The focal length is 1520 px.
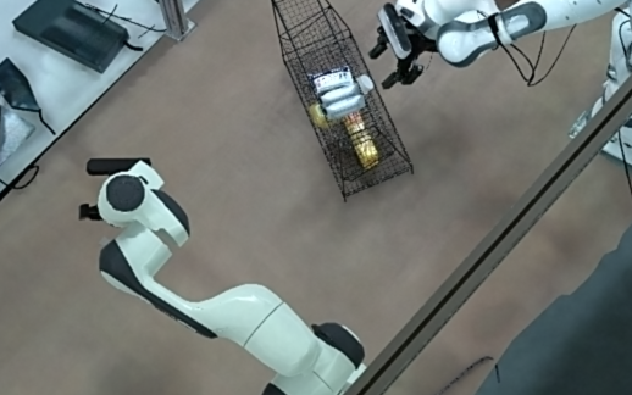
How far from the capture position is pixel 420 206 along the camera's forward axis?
11.889 feet

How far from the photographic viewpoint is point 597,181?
11.883 ft

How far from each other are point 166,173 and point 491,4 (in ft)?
3.106

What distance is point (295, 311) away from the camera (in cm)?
355.6

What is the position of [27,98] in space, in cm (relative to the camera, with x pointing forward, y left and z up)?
(375.5, 70.8, 24.4)

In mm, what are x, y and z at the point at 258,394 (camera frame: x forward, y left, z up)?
(3497, 133, -452)

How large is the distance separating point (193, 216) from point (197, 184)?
80 mm

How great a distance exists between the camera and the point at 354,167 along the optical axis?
3.664 m

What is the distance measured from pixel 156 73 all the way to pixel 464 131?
0.772 meters

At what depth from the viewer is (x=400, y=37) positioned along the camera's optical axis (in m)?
3.250

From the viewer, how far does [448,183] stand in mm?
3639

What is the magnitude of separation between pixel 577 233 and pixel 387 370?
1437 mm

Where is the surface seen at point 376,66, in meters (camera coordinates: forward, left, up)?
(3.747, -0.149, 0.324)

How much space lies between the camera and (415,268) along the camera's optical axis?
3575 mm

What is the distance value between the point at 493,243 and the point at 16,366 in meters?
1.594

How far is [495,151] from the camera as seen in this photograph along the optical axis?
3659 mm

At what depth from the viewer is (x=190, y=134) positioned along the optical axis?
12.181ft
